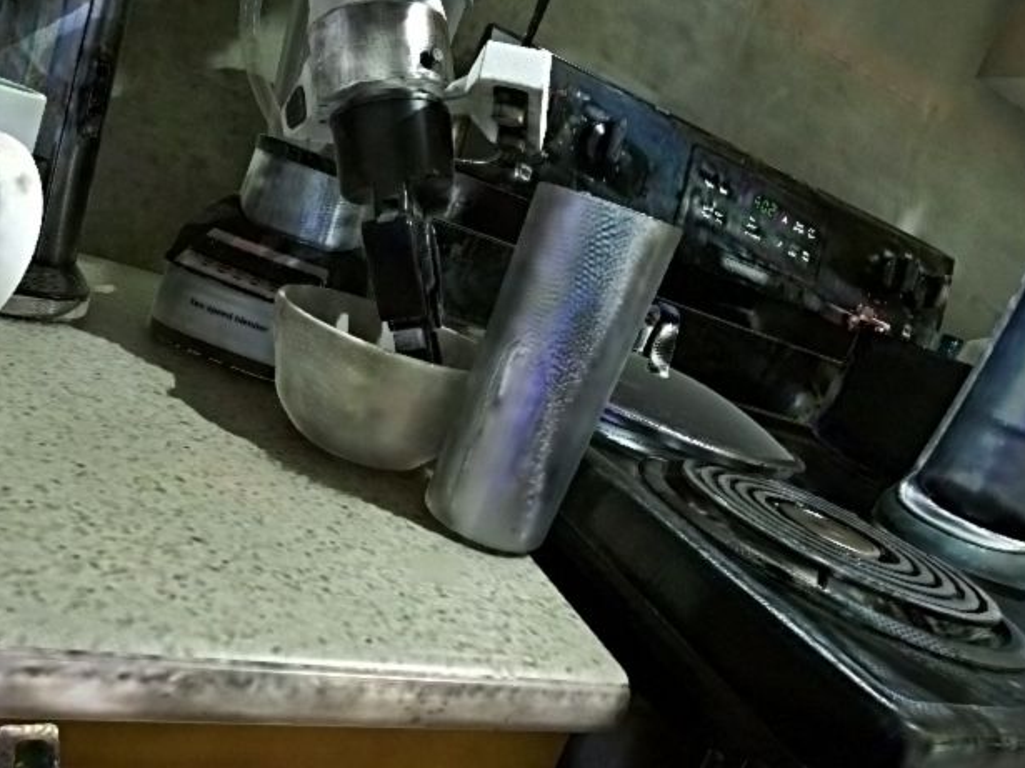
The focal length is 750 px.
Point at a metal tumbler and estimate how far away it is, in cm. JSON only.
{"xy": [535, 412], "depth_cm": 38.5}
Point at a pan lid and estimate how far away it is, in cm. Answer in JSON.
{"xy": [660, 403], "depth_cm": 55.0}
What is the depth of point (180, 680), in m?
0.25
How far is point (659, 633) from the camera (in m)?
0.36
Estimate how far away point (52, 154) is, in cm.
55.8
